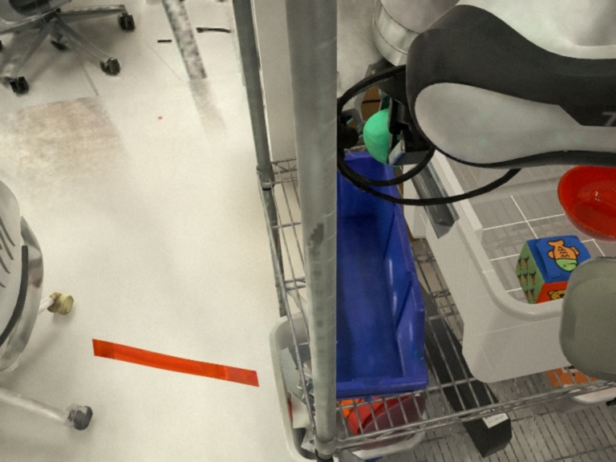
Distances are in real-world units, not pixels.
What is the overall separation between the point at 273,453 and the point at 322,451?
2.411 feet

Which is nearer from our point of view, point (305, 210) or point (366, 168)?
point (305, 210)

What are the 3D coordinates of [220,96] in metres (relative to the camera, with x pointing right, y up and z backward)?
(-0.364, 0.562, -2.330)

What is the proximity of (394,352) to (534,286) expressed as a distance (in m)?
0.220

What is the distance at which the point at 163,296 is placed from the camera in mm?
1718

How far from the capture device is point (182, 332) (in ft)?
5.370

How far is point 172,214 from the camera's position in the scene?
1.928 metres

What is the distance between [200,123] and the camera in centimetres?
222.5

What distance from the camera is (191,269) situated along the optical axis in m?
1.777

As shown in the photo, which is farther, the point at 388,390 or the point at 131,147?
the point at 131,147

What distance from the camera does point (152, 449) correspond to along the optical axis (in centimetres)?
142.7

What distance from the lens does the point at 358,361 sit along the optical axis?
785 millimetres

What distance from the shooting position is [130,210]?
1946 mm

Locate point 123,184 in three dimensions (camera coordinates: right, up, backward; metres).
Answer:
(-0.669, 0.168, -2.026)

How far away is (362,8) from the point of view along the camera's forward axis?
0.476 metres

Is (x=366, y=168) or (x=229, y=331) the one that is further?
(x=229, y=331)

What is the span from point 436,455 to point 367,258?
75.2cm

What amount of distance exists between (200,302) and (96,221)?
520 millimetres

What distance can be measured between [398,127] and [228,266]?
1285mm

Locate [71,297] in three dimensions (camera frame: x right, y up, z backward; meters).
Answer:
(-0.715, -0.203, -1.688)

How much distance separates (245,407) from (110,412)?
36.4 centimetres

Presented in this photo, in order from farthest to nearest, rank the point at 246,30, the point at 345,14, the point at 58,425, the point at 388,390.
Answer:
the point at 58,425 → the point at 246,30 → the point at 388,390 → the point at 345,14

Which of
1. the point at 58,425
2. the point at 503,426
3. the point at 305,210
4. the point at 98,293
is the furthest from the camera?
the point at 98,293
